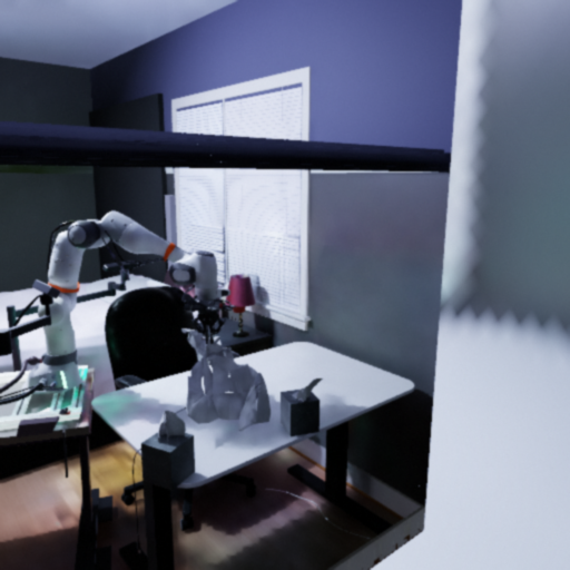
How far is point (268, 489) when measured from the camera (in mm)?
2646

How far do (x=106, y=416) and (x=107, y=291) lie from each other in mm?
907

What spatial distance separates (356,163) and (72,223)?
1.063 meters

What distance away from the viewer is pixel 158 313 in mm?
2705

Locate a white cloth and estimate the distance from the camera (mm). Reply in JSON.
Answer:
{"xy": [219, 383], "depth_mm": 1854}

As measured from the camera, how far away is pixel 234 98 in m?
3.091

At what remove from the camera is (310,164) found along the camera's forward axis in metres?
1.551

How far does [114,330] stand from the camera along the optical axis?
254.3 cm

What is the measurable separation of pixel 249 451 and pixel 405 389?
0.814 metres

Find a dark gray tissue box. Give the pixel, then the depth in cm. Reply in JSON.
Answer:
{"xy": [300, 420], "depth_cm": 175.6}

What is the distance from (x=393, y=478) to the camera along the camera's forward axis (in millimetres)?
2486

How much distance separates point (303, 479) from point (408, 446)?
25.51 inches

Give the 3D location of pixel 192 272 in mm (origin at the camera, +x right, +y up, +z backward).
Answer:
(-341, 47, -1842)

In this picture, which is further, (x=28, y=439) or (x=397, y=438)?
(x=397, y=438)

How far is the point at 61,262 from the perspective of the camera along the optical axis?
191.5cm

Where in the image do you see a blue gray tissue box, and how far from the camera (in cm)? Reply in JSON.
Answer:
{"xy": [179, 458], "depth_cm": 146.9}

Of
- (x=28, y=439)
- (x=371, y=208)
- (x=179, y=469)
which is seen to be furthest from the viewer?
(x=371, y=208)

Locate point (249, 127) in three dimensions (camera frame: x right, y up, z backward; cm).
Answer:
(-21.0, 94.5, -300.7)

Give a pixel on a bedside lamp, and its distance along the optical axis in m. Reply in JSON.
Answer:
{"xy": [241, 297], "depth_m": 2.985}

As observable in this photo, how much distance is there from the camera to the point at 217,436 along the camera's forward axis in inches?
69.13

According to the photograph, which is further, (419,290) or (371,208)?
(371,208)
